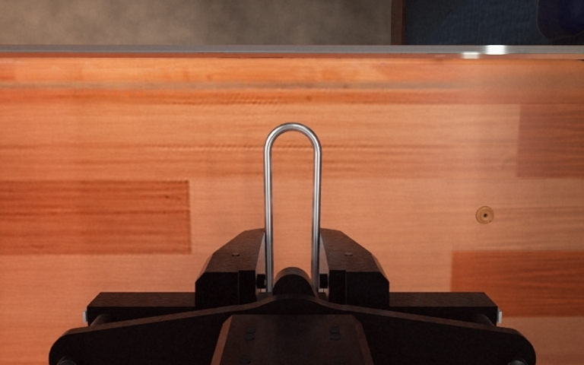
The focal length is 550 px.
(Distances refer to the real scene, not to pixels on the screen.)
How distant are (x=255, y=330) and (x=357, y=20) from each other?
0.62 metres

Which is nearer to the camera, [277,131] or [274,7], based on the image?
[277,131]

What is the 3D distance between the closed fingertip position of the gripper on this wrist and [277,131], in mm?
46

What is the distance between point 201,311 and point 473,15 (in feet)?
1.18

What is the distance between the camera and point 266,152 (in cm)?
16.6

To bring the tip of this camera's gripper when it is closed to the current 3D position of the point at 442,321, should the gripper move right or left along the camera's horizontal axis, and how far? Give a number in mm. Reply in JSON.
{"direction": "right", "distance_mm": 32}

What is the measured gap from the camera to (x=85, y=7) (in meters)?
0.66

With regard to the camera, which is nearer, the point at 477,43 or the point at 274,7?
the point at 477,43

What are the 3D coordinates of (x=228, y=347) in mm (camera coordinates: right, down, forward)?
(-11, 30, 98)

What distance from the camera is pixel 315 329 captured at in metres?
0.11

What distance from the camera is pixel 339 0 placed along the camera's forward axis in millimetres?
667

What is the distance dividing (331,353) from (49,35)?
67.5 centimetres

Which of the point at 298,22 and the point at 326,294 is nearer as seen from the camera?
the point at 326,294

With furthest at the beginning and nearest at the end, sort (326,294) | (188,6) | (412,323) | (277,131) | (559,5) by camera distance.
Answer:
(188,6)
(559,5)
(277,131)
(326,294)
(412,323)

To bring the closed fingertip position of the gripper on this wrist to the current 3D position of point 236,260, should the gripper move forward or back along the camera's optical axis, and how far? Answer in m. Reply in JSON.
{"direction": "back", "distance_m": 0.044}

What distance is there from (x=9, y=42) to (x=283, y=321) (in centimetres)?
68.0

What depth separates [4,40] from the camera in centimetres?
66.4

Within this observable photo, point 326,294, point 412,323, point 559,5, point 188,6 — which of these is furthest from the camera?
point 188,6

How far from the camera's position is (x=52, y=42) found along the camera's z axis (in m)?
0.67

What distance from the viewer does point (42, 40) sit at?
66.5 cm

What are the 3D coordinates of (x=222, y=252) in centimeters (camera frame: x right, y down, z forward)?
(-1.8, 1.9, 14.5)

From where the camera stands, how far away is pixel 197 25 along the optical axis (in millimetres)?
667

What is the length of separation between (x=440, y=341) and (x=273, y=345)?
39 mm

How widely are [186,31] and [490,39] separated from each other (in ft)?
1.33

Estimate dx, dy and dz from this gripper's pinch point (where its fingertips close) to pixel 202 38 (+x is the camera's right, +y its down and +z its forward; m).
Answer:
(-0.109, -0.203, 0.487)

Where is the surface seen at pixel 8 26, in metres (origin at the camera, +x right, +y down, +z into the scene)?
(-0.341, -0.188, 0.662)

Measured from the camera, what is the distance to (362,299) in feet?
0.42
